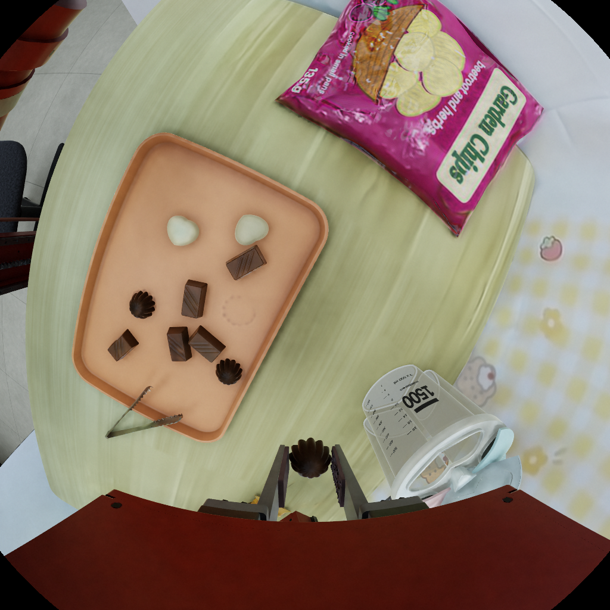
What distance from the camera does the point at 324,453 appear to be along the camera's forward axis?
16.4 cm

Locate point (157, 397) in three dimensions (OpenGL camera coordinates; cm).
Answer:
(-18.2, -11.4, -28.7)

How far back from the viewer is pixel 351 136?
23.9cm

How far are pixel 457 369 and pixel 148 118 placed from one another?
0.504 m

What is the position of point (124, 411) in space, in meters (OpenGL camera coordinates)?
(-0.244, -0.144, -0.289)

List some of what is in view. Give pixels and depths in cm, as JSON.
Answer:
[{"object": "magenta chips bag", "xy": [408, 88], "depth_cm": 18.6}, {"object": "brown chocolate bar", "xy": [118, 347], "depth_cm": 25.1}, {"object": "round dark chocolate", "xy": [301, 457], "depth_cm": 15.8}, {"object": "white chocolate heart", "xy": [244, 232], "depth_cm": 24.3}]

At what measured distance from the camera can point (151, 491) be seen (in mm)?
331

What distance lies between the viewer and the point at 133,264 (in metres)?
0.247

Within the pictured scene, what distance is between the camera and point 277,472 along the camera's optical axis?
0.130 meters

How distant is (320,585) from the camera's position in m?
0.040

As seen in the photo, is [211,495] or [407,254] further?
[211,495]

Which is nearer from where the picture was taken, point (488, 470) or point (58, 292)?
point (488, 470)

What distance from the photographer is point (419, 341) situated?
314mm

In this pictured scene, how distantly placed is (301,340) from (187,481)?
0.298m

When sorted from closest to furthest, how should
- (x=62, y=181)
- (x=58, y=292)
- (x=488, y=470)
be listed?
(x=488, y=470), (x=62, y=181), (x=58, y=292)

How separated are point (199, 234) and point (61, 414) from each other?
37.2 centimetres

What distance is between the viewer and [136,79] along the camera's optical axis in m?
0.193

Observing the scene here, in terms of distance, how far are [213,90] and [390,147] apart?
0.649 feet
